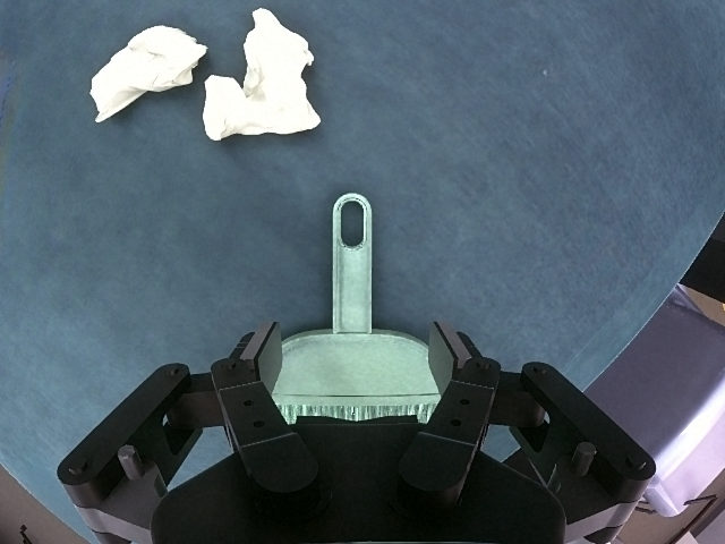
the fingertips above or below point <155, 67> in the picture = Below.
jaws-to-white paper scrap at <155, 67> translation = Left 0.106 m, up 0.136 m, forward 0.034 m.
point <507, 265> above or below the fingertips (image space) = Above.
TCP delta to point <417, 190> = Right 0.034 m, up 0.062 m, forward 0.055 m.
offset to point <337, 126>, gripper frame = Left 0.009 m, up 0.097 m, forward 0.055 m.
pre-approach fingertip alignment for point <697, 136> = Right 0.263 m, up 0.124 m.
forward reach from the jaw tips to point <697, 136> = 0.055 m.
